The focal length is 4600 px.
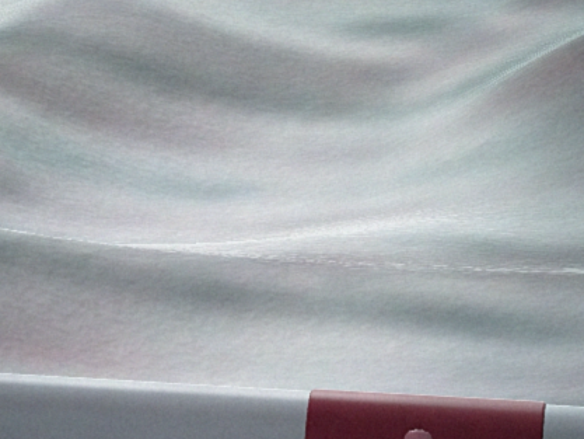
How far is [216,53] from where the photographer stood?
2.142ft

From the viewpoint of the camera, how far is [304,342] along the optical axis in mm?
523

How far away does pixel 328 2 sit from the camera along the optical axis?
0.68 metres

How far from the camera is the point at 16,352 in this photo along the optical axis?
0.51m

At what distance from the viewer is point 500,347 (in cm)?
52.6

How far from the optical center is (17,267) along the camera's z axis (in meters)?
0.52

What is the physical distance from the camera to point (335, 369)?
51.9 centimetres

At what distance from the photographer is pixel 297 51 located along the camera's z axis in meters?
0.66

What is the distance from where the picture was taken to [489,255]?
559 mm
